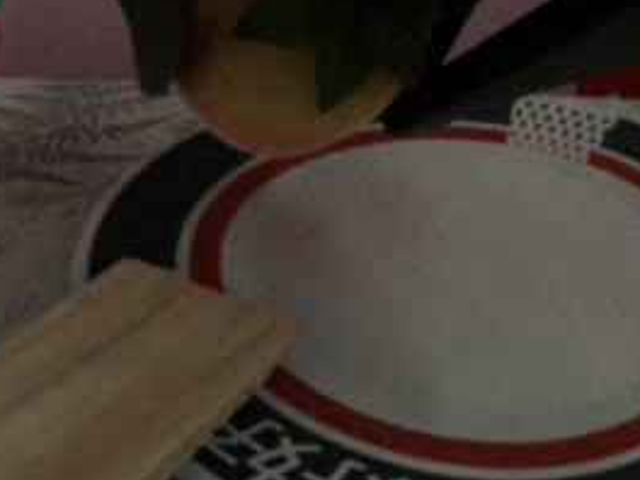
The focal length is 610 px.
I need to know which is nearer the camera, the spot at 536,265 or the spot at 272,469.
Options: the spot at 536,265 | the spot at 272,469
the spot at 272,469
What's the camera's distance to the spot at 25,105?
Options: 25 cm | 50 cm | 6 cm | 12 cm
25 cm
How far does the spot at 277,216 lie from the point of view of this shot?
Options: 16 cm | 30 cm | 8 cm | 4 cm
16 cm
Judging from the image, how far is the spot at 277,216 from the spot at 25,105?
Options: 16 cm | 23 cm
16 cm
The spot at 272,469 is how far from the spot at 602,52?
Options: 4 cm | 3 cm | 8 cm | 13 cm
8 cm
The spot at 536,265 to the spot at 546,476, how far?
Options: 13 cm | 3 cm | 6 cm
6 cm
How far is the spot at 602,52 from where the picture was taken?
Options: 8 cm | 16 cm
8 cm
